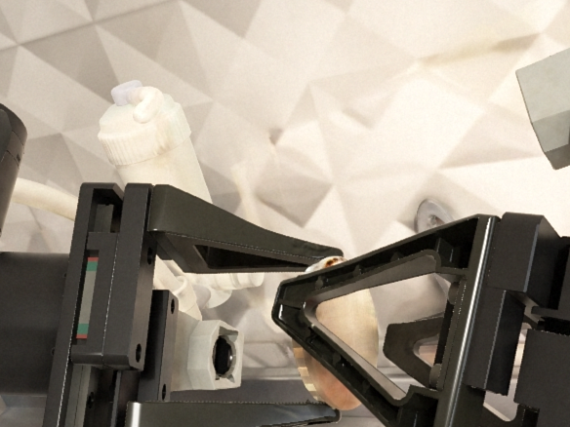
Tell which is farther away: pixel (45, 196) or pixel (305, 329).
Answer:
Pixel (45, 196)
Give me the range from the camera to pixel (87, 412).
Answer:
About 22.2 centimetres
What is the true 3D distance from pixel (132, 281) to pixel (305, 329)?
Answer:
About 6.8 centimetres
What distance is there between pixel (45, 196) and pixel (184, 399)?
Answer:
About 36.4 centimetres
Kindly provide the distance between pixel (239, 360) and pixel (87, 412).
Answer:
About 12.8 centimetres
